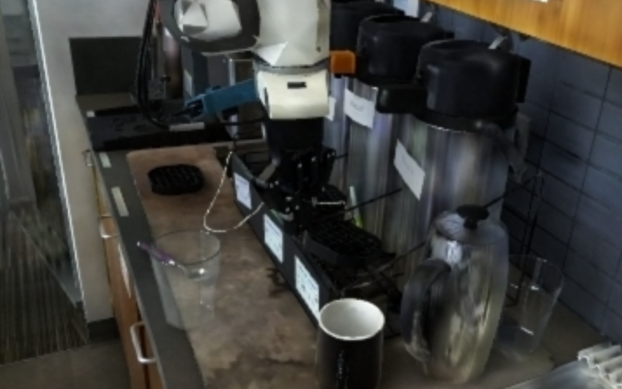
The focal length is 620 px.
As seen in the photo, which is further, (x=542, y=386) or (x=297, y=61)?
(x=542, y=386)

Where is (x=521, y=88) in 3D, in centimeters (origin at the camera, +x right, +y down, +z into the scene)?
(29.1, -14.7, 83.5)

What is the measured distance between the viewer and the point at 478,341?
758mm

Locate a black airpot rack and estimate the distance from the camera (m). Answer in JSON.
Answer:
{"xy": [262, 224], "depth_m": 1.083}

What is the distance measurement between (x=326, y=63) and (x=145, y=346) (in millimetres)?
821

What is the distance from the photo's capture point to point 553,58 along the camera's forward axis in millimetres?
915

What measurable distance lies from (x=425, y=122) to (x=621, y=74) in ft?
0.906

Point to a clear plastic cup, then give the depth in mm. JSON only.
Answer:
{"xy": [192, 285], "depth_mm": 851}

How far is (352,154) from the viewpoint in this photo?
102.7 centimetres

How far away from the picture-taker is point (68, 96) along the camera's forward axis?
1807 mm

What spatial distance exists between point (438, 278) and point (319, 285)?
0.197 metres

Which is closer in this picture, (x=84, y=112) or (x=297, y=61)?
(x=297, y=61)

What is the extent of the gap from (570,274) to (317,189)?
1.441 feet

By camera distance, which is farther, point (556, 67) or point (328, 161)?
point (556, 67)

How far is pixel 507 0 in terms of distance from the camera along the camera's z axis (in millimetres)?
550

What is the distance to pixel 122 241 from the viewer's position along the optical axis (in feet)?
3.663

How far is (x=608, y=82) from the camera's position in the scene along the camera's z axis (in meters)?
0.822

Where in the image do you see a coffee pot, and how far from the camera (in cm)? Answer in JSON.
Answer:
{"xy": [471, 285], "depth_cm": 71.9}

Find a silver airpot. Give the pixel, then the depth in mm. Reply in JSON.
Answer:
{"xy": [474, 157], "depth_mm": 799}

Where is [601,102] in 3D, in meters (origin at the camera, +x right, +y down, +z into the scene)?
(0.410, -0.131, 0.839)

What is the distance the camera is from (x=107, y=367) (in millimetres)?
2084

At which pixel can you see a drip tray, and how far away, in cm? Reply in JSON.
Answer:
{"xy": [328, 255], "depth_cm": 84.9}
